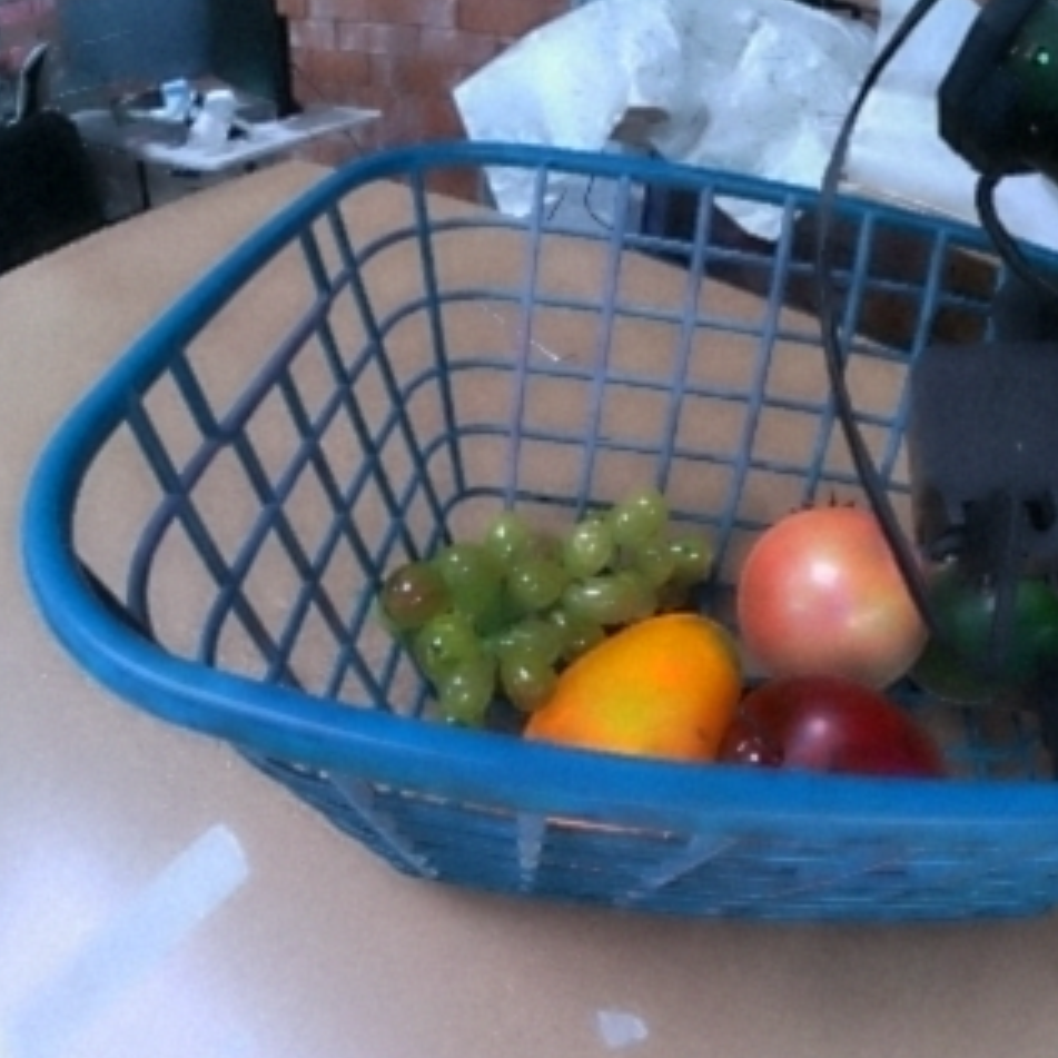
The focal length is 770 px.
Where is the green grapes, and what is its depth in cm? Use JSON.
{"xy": [438, 619], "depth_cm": 23.5}
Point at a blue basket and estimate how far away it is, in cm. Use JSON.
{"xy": [882, 826], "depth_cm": 7.6}
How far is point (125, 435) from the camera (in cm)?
39.4
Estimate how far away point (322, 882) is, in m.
0.227
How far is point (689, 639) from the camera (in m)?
0.247
